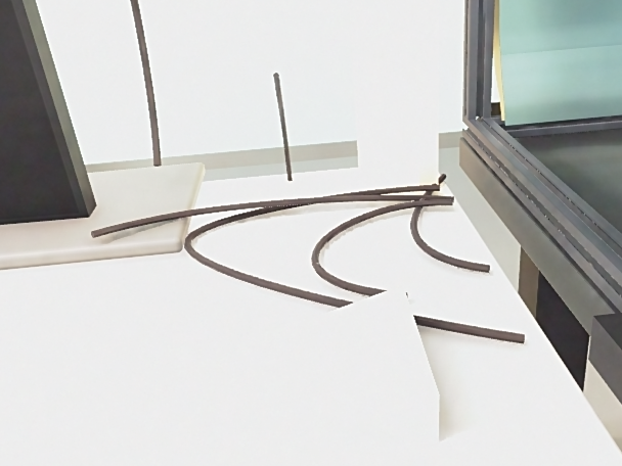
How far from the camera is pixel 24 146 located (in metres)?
0.459

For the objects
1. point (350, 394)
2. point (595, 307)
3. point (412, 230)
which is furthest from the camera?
point (412, 230)

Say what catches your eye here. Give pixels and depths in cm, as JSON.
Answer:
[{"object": "desk cables", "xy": [222, 268], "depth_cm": 41.6}]

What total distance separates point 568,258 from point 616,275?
2.18 inches

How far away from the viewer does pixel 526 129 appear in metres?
0.570

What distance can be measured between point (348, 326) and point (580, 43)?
34.1cm

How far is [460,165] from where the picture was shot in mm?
596

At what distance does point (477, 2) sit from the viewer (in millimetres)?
525

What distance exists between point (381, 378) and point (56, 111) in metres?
0.293

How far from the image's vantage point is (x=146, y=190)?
1.743 feet

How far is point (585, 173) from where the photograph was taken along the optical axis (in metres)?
0.487

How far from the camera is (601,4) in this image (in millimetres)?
517

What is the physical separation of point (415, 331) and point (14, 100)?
30.8 centimetres

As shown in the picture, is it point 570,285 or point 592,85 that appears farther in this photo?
point 592,85

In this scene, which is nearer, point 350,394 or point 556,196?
point 350,394

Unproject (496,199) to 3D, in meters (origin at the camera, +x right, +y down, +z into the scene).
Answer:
(0.139, -0.025, 0.495)

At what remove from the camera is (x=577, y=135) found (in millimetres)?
568

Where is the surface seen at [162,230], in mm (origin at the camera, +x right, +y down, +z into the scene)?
(-101, -2, 457)
